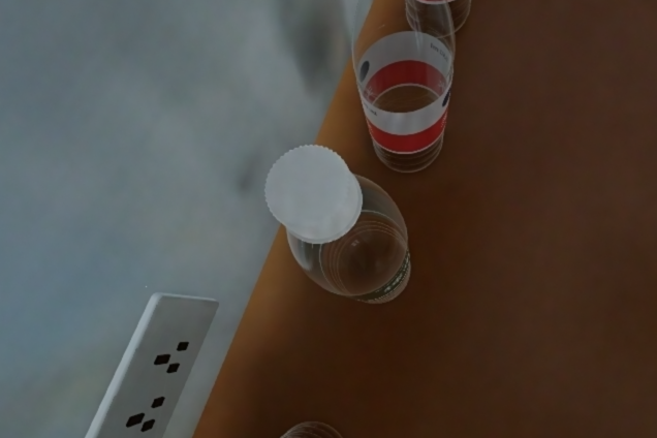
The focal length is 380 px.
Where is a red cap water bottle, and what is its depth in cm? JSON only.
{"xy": [398, 84], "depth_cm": 21.9}
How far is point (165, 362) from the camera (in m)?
0.247
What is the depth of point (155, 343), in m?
0.234
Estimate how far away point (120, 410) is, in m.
0.222
